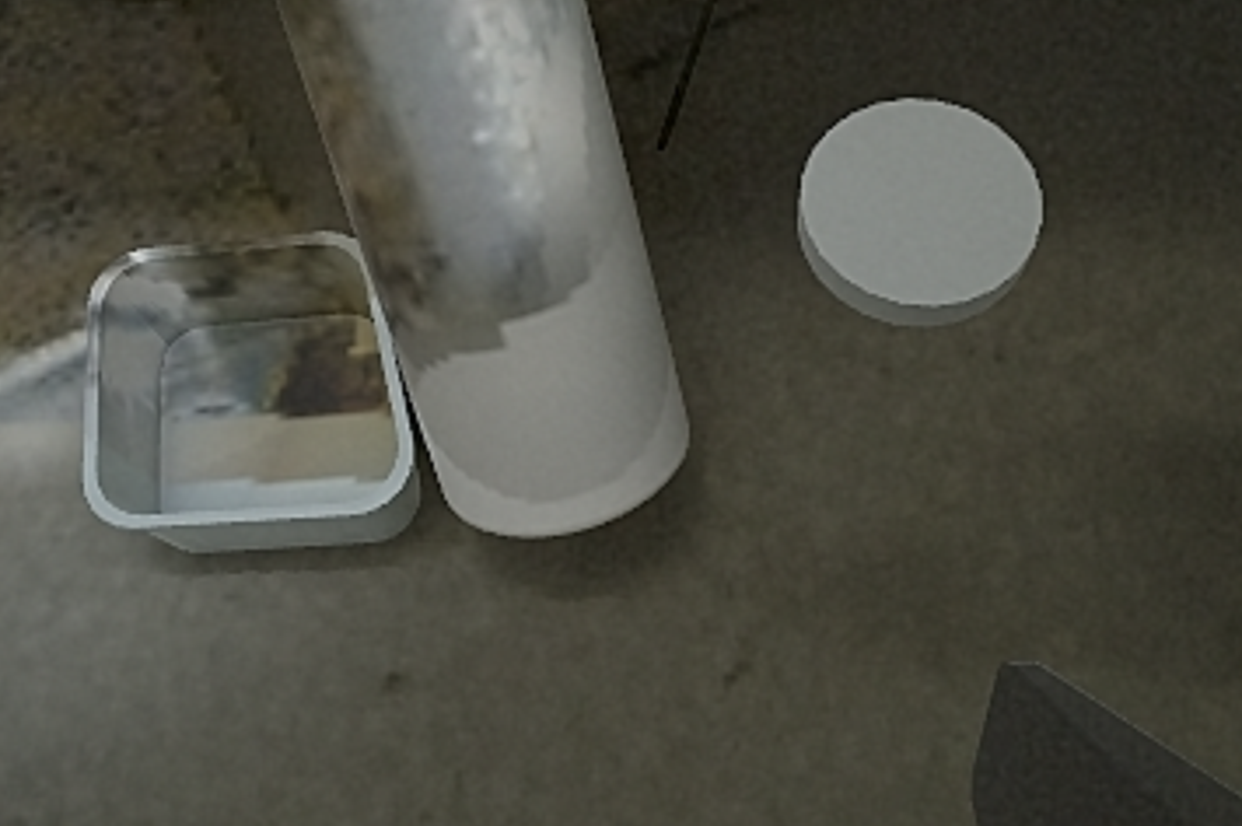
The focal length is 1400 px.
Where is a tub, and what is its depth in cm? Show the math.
Location: (295, 358)
Opposite edges: (229, 241), (257, 549)
Size in pixels = √((257 − 229)² + (549 − 241)²) = 309 px
True size ≈ 14.0 cm
Depth = focal length × true size ÷ size in pixels = 1400 × 14.0 ÷ 309 = 63.4 cm
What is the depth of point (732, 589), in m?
0.619
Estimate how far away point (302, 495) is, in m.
0.655
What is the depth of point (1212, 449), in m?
0.626
